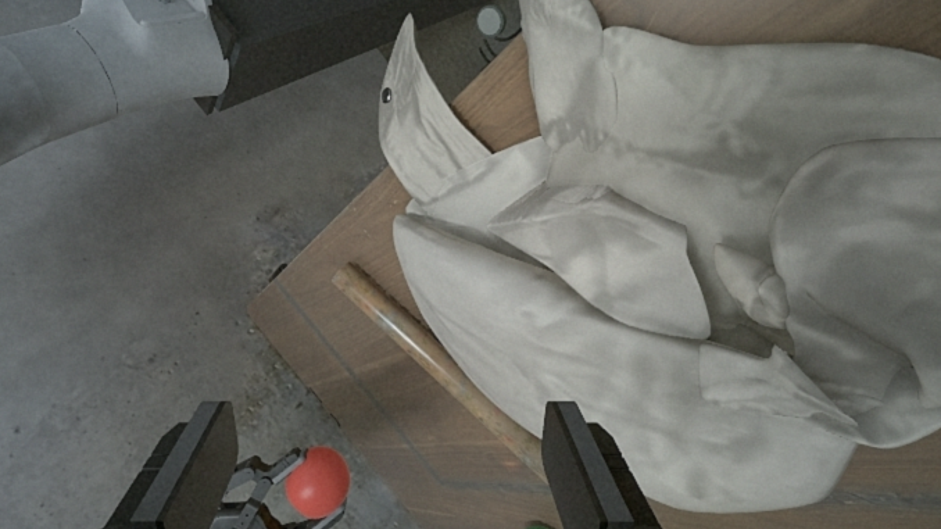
<question>Jaw opening for the red ball @ (318, 492)?
A) 7.7 cm
B) 15.8 cm
C) 5.4 cm
D) 11.0 cm</question>
<answer>C</answer>
<question>In this image, which is closer: the red ball @ (318, 492) or the off-white jacket?
A) the red ball
B) the off-white jacket</question>
<answer>B</answer>
